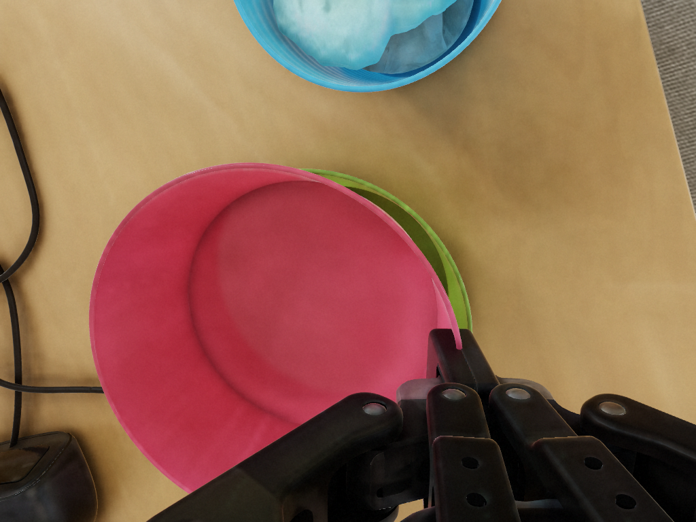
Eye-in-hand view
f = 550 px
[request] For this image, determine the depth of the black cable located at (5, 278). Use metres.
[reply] 0.280 metres
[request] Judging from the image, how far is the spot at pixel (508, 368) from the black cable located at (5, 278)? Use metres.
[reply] 0.251 metres
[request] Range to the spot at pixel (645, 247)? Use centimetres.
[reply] 21.3 centimetres
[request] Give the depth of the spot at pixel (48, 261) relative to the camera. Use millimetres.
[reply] 279 millimetres
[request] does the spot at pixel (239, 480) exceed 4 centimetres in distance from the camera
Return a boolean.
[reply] true
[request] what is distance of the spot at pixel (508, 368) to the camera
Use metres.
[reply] 0.237 metres
